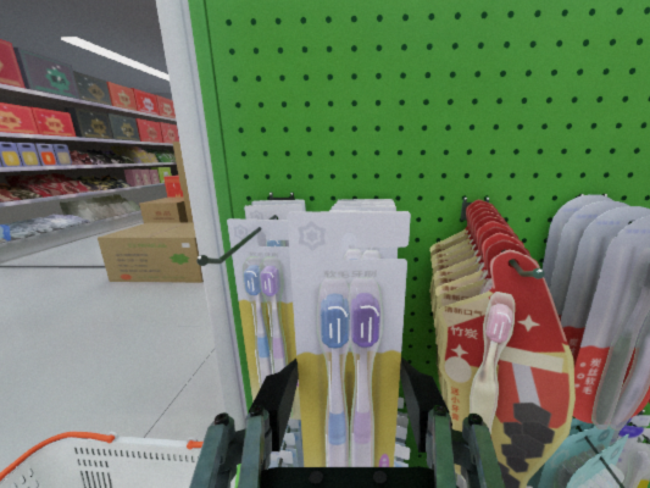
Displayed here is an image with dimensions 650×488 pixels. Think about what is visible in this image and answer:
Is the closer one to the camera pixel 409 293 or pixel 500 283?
pixel 500 283

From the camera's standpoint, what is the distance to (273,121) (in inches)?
12.52

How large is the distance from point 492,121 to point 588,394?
0.299m

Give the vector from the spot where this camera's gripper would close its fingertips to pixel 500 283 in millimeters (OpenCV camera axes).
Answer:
(115, -44, 16)

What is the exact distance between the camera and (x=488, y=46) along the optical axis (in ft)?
0.876

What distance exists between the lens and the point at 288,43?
293mm

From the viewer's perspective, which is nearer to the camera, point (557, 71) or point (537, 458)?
point (537, 458)

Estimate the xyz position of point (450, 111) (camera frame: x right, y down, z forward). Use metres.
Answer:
(0.134, -0.140, 0.289)

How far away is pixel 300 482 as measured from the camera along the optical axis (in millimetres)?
89

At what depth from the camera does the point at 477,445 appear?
0.293 ft

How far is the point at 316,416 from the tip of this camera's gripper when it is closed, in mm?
43

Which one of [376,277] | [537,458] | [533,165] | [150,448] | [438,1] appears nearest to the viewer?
[376,277]

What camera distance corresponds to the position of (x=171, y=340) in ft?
4.806

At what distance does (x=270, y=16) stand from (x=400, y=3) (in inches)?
5.05

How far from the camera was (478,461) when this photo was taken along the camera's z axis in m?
0.085

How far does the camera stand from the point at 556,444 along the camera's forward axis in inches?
8.27

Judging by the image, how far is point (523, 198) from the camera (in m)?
0.302

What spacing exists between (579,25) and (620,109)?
94mm

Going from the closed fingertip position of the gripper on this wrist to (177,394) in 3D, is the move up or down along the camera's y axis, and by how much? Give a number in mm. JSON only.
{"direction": "down", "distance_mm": 488}

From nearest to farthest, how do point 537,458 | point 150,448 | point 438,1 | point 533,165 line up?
point 537,458
point 438,1
point 533,165
point 150,448

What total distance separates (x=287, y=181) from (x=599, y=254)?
0.332m

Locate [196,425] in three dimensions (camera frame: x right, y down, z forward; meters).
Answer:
(-0.413, 0.597, 0.990)

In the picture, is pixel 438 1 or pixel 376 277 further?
pixel 438 1

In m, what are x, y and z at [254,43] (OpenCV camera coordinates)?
(-0.069, -0.205, 0.298)

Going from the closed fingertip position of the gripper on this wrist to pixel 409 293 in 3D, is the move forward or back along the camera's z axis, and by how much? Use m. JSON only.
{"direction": "forward", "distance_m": 0.171}

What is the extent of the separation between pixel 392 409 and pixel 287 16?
1.172 ft

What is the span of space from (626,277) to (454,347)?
0.541 feet
